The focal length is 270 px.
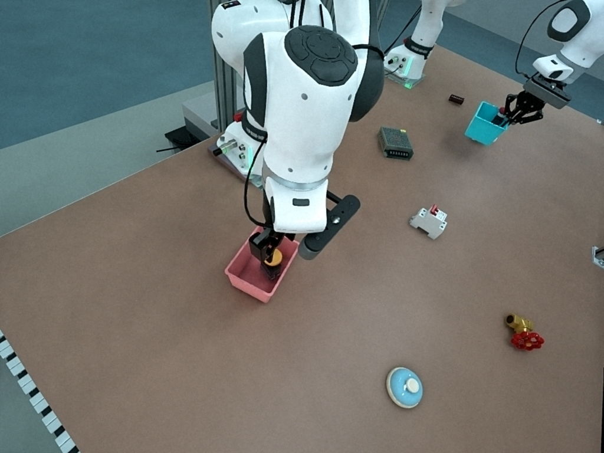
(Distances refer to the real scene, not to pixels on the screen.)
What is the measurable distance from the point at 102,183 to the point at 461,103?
6.564 ft

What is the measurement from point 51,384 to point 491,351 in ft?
2.851

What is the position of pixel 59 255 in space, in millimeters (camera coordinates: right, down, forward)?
(-514, 61, 568)

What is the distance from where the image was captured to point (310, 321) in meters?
0.581

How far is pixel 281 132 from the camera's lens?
26.9 cm

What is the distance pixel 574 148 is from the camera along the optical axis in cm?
127.4

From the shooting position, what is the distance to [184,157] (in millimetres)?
792

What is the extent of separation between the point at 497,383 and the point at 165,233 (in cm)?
81.7

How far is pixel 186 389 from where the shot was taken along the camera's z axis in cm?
47.4

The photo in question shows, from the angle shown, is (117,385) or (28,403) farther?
(28,403)

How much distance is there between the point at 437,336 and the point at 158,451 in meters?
0.578

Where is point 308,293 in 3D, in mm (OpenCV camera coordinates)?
(14, 154, 617)

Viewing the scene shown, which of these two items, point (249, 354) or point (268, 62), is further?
point (249, 354)

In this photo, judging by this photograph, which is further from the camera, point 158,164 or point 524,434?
point 158,164

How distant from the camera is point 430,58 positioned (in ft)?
5.308

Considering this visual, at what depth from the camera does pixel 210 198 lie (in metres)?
0.723

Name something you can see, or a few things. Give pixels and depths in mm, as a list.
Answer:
- white circuit breaker (435, 221): 739 mm
- grey metal power supply (401, 150): 966 mm
- blue box (476, 132): 940 mm

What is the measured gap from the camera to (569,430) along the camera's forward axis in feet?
1.795
